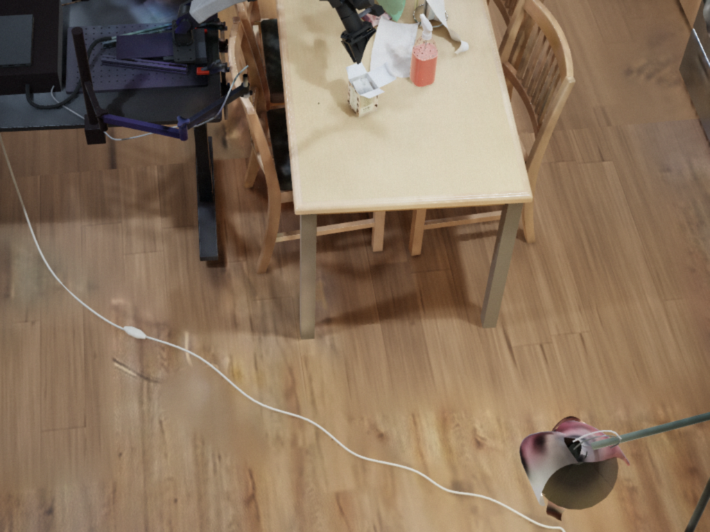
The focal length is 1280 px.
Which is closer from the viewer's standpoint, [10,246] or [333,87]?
[333,87]

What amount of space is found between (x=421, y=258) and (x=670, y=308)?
0.942m

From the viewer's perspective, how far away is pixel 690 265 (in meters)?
4.867

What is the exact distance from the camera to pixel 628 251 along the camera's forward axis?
16.071 feet

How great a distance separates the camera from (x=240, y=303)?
4.688 metres

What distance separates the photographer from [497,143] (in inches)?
164.20

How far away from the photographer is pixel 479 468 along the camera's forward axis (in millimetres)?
4314

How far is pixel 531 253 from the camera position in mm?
4873

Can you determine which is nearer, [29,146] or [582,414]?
[582,414]

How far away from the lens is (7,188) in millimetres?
4975

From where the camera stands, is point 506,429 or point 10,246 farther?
point 10,246

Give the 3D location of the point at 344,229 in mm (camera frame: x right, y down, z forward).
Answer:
(-40, -134, 4703)

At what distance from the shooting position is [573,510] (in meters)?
4.232

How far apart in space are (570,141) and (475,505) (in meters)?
1.711

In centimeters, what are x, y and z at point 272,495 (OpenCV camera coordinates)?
(-27.4, 76.0, 422.6)

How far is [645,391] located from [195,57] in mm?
1946

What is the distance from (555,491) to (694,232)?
2.054m
